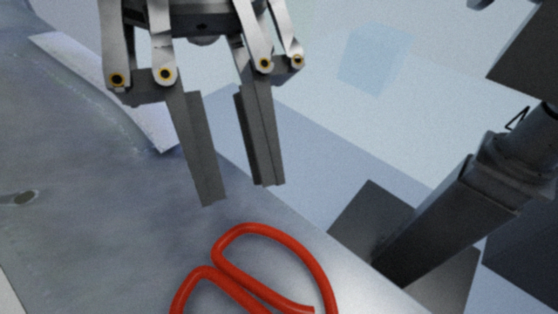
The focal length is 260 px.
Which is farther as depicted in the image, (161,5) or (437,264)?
(437,264)

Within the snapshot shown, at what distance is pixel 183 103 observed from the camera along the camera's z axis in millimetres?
122

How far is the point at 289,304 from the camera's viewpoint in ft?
0.50

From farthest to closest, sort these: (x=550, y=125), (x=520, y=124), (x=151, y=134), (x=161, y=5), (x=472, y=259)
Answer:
(x=472, y=259)
(x=520, y=124)
(x=550, y=125)
(x=151, y=134)
(x=161, y=5)

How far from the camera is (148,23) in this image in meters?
0.12

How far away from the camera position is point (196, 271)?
0.527 ft

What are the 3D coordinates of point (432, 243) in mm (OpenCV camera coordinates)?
(456, 257, 757)

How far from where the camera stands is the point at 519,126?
0.52m

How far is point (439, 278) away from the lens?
103.6cm

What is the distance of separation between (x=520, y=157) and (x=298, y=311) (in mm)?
612

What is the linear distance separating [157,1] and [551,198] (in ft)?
2.37

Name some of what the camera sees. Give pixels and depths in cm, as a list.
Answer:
- red handled scissors (227, 274): 16.3 cm

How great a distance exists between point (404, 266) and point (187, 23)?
39.66 inches

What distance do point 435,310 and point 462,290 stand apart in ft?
0.52

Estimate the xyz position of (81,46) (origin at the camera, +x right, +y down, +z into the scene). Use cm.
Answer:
(-25.9, -14.5, 33.5)

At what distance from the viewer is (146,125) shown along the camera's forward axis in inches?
9.81

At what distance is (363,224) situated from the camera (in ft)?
3.82

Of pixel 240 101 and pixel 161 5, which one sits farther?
pixel 240 101
